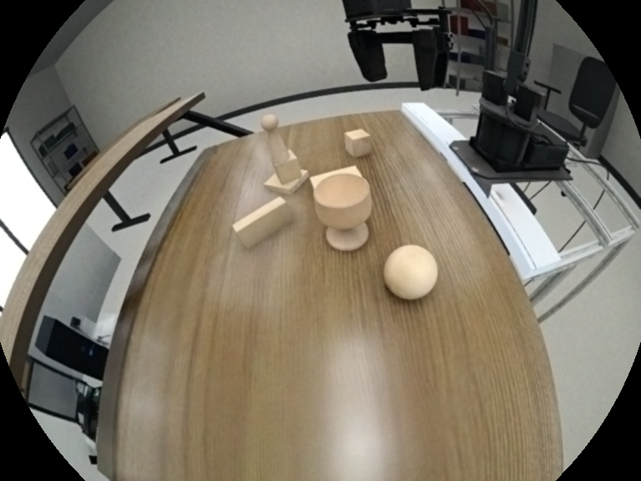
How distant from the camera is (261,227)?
0.234 meters

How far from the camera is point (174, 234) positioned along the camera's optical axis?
286 millimetres

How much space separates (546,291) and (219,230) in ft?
1.667

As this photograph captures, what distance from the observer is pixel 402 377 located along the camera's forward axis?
13.6cm

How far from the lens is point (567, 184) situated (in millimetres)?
233

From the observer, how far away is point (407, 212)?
23.4cm

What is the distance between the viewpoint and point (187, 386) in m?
0.150

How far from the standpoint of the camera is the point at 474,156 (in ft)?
0.971

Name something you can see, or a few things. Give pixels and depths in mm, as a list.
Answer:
- wooden ball (402,271): 150 mm
- rectangular wooden block (276,220): 241 mm
- wooden goblet (347,193): 212 mm
- flat square wooden block (275,183): 295 mm

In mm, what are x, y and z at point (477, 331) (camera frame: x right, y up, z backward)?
(123, -71, -143)

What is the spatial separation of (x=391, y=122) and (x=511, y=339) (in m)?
0.401

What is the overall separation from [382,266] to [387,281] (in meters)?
0.037

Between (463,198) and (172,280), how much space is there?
0.356 meters

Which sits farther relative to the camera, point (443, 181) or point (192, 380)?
point (443, 181)

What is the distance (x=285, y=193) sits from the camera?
0.291m

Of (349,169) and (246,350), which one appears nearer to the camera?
(246,350)

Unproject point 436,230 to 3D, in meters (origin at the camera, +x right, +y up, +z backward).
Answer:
(0.117, 0.010, -0.212)

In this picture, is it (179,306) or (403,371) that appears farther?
(179,306)
